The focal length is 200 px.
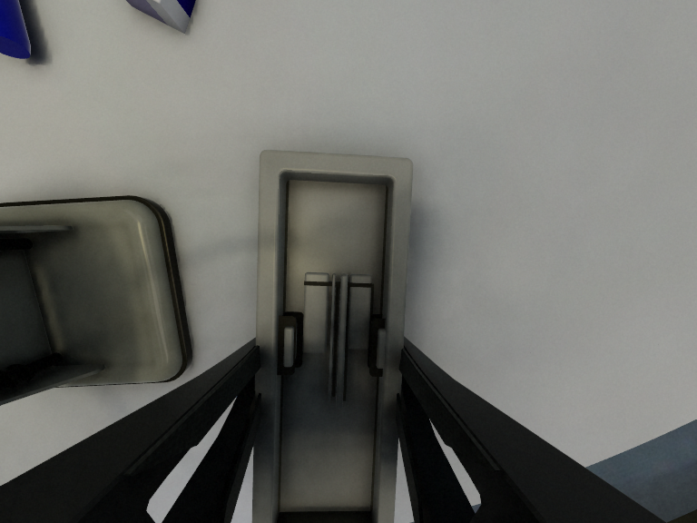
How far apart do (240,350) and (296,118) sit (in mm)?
110

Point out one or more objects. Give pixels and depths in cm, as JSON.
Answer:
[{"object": "grey plastic tray", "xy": [312, 221], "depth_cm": 8.6}]

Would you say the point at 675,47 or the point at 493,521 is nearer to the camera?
the point at 493,521

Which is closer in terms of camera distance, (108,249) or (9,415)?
(108,249)

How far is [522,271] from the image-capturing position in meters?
0.114

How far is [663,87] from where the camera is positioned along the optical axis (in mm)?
102

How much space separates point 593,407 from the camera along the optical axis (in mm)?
126

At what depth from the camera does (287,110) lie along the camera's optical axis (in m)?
0.104

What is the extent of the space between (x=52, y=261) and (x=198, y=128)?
10.2 centimetres

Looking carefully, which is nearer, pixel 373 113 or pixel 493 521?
pixel 493 521

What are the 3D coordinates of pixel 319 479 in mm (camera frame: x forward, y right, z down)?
(91, -13, 97)

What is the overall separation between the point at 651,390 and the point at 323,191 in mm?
225

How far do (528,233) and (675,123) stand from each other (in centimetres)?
8.8

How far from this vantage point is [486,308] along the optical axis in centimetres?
11.7

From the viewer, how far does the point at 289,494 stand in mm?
91

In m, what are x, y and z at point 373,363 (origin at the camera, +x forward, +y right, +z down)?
(0.083, 0.010, 0.041)

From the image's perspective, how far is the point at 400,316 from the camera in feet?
0.262

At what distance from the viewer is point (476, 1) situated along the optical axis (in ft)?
0.318
